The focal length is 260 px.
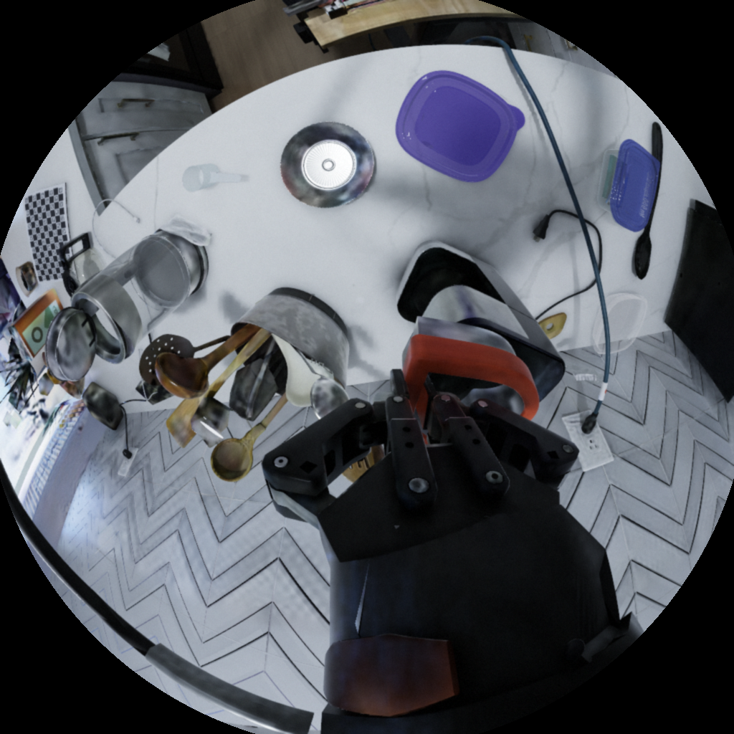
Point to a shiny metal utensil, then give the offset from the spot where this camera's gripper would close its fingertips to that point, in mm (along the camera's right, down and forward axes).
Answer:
[215,416], offset (-253, 64, 175)

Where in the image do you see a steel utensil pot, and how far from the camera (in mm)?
(311, 330), 400 mm

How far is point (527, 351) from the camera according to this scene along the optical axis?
0.223 m

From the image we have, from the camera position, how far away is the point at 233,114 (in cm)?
23.6

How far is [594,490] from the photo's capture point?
295 millimetres

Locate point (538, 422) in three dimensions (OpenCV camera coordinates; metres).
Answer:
(0.331, 0.107, 0.428)

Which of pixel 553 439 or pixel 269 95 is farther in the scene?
pixel 269 95

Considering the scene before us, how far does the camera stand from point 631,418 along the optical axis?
0.345m

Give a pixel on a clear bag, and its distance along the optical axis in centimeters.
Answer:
[187, 230], 35.5 centimeters

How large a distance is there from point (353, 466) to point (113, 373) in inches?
39.25

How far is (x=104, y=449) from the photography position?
0.717m

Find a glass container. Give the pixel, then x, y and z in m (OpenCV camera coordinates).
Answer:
(139,287), at (-0.324, -0.113, 0.266)

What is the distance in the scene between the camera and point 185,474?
0.546 meters

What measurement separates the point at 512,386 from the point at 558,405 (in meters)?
0.430

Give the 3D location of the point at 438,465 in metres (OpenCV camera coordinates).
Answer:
(0.025, 0.035, 0.087)

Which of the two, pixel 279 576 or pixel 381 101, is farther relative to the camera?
pixel 279 576

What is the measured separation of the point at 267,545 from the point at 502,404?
0.460 m

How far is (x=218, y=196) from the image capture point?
33.3 centimetres

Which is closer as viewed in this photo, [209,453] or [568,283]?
[568,283]

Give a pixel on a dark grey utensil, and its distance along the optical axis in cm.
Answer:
(264, 368), 40.5 cm

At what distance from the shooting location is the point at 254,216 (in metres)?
0.365

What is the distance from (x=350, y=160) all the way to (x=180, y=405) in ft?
1.522

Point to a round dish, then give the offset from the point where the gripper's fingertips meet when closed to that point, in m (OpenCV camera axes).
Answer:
(335,165), offset (-0.072, -0.309, 0.141)
